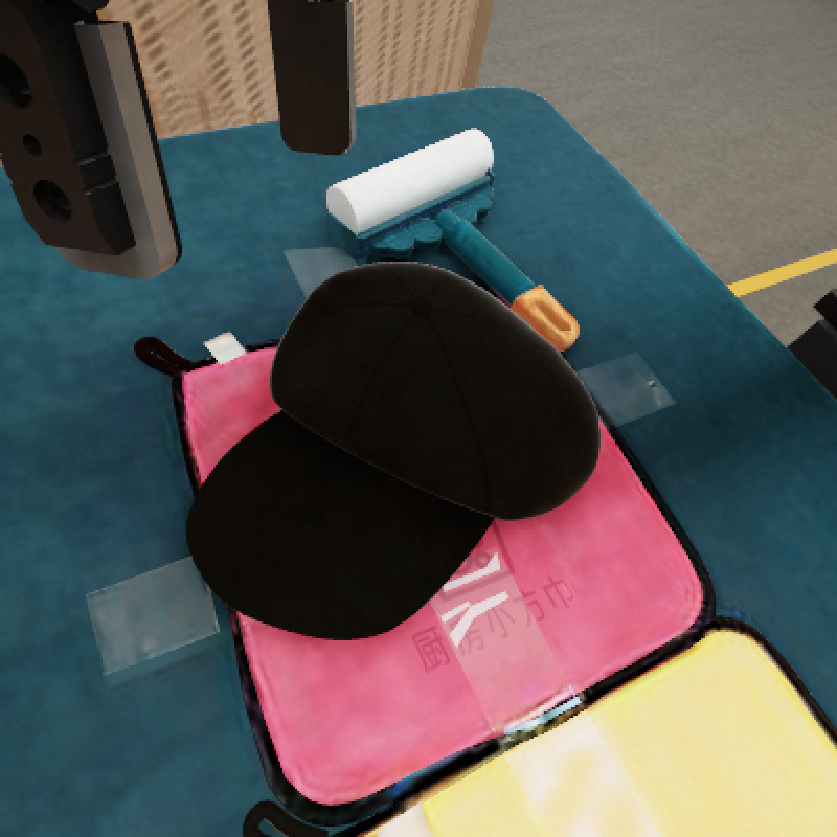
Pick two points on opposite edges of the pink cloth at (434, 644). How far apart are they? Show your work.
True span ≈ 29.4 cm
Edges: (261, 762), (658, 492)
Span in the image = √((658 − 261)² + (762 − 492)²) = 480 px
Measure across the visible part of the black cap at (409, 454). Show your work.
True span ≈ 22.0 cm
Edges: (312, 636), (495, 297)
Span in the image = √((495 − 312)² + (636 − 297)²) = 385 px
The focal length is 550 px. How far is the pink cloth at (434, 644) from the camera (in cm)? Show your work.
Depth = focal length × true span / span in the image = 550 × 29.4 / 480 = 33.7 cm
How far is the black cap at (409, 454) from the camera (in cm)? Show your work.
Depth = focal length × true span / span in the image = 550 × 22.0 / 385 = 31.4 cm
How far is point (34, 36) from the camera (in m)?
0.071
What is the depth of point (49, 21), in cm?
7.2
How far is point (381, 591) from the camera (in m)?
0.315
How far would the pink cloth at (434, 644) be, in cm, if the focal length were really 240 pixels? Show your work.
Depth = focal length × true span / span in the image = 240 × 29.4 / 480 = 14.7 cm
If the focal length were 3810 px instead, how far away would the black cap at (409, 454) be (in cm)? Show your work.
Depth = focal length × true span / span in the image = 3810 × 22.0 / 385 = 217.7 cm
